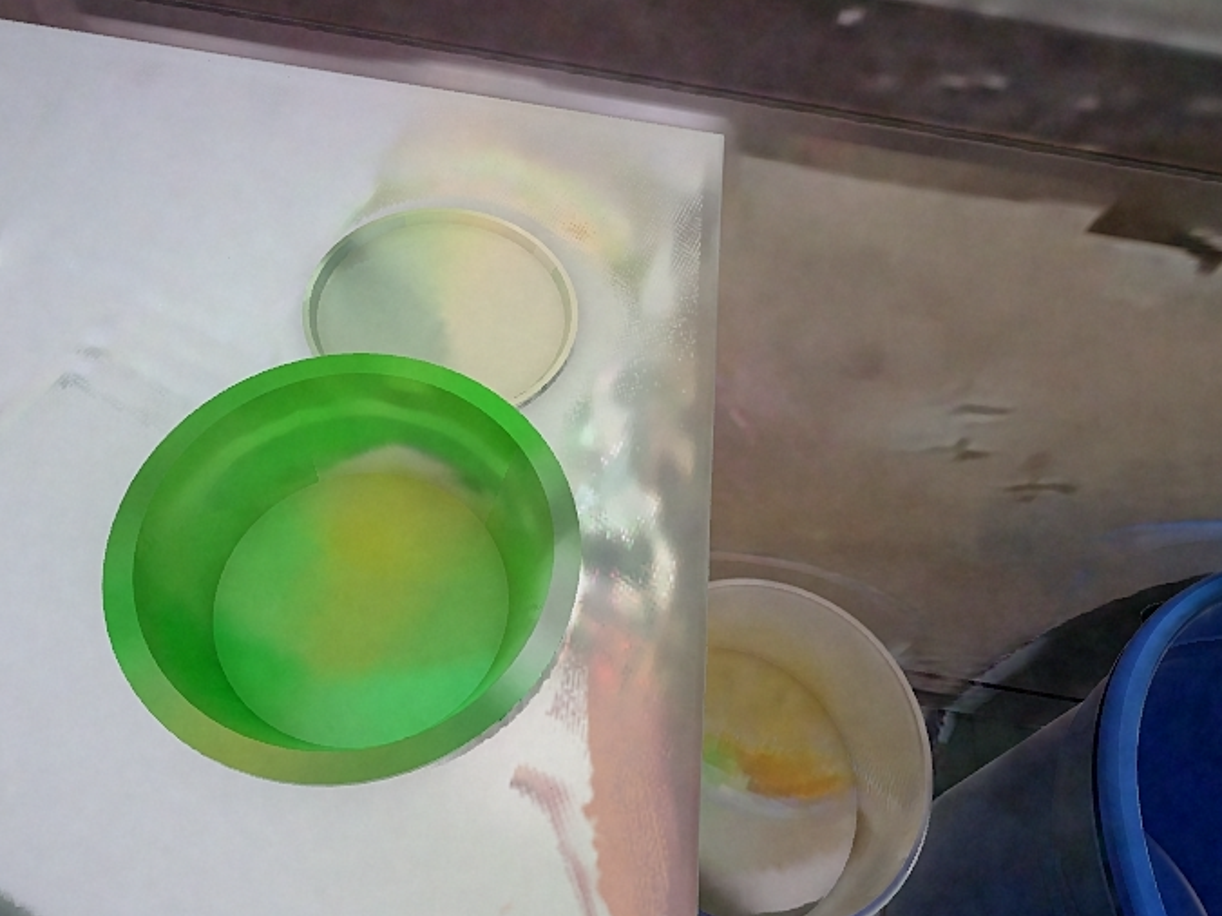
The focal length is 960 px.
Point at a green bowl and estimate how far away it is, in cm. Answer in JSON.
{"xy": [265, 540], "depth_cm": 36.5}
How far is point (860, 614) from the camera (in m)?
1.06
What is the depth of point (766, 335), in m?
0.69
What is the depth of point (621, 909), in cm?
32.7
